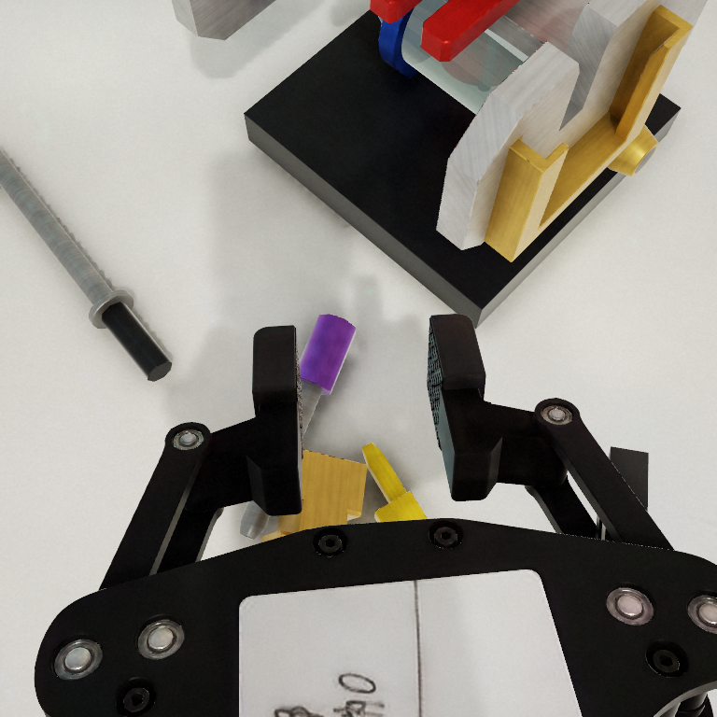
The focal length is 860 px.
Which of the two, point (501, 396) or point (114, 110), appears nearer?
point (501, 396)

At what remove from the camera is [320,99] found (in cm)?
31.1

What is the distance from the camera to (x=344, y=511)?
0.256 metres

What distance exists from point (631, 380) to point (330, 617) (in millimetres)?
206

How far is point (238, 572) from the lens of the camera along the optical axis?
116 mm

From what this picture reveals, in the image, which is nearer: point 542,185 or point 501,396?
point 542,185

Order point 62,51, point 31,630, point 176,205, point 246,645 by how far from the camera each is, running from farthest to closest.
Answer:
point 62,51
point 176,205
point 31,630
point 246,645

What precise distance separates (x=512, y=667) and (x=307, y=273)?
0.705ft

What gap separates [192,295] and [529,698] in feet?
0.735

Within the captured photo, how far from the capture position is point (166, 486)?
133 mm

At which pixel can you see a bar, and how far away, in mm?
(134, 339), 281 mm

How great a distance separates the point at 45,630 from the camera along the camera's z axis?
0.261 metres

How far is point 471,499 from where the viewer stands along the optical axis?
0.487 ft

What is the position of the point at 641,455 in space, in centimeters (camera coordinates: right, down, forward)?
(4.6, 1.6, 13.9)

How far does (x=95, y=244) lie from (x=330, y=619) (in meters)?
0.231

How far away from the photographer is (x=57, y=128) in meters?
0.328

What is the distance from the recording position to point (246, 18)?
0.838 ft

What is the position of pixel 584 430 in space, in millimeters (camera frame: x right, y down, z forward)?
(37, 12, 140)
